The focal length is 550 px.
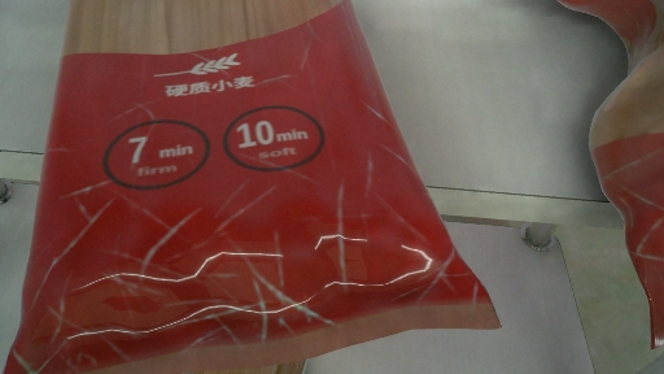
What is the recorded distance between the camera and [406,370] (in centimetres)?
38.7

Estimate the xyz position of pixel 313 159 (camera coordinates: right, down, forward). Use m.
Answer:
(-0.004, -0.006, 0.111)

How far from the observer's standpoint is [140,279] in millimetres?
95

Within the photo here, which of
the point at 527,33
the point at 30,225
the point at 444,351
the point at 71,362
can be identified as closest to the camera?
the point at 71,362

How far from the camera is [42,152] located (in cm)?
14.9

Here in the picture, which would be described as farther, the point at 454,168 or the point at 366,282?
the point at 454,168

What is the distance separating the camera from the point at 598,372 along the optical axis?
48.5 centimetres

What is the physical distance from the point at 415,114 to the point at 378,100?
47 millimetres

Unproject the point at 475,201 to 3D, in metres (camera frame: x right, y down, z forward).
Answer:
(0.041, 0.004, 0.158)

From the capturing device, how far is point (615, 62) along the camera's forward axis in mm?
199

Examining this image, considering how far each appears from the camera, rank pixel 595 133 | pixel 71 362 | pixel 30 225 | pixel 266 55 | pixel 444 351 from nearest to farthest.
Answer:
1. pixel 71 362
2. pixel 266 55
3. pixel 595 133
4. pixel 444 351
5. pixel 30 225

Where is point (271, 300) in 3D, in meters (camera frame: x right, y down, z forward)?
(-0.011, 0.021, 0.101)

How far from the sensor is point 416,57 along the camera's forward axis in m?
0.191

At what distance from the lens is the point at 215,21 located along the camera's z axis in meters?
0.142

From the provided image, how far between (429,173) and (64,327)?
0.101 meters

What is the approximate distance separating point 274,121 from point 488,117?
8.5 centimetres

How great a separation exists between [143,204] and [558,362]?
38.1 cm

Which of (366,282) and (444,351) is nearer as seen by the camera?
(366,282)

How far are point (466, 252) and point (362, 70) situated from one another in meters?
0.348

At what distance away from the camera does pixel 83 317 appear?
0.097 meters

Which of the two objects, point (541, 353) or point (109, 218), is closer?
point (109, 218)

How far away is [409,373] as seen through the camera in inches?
15.20

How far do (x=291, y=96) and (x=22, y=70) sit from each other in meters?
0.098
